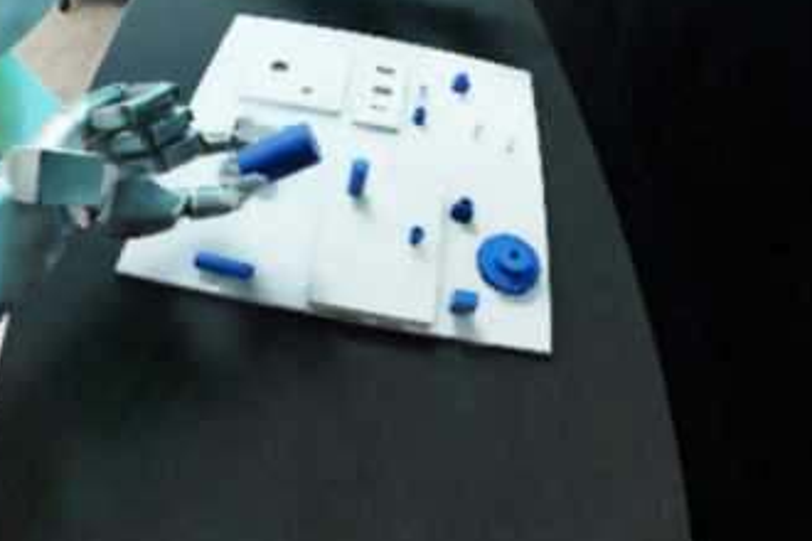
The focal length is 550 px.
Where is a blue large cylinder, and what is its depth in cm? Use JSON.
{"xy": [301, 148], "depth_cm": 39.0}
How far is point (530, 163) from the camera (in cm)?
57.0
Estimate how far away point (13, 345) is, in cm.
39.4
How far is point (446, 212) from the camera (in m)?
0.518
